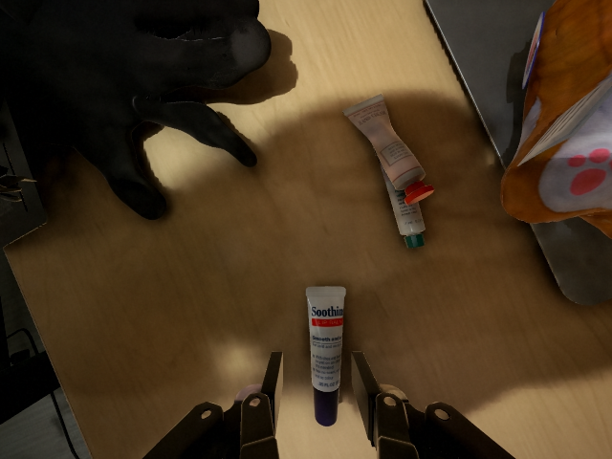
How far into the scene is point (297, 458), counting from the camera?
5.8 inches
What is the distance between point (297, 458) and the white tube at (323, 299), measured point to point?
4.6 inches
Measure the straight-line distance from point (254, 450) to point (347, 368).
3.9 inches
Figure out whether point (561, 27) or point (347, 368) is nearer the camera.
point (561, 27)
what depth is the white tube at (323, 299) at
5.6 inches
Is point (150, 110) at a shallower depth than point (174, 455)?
no
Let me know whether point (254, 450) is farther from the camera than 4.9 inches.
no
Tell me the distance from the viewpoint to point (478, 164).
5.7 inches
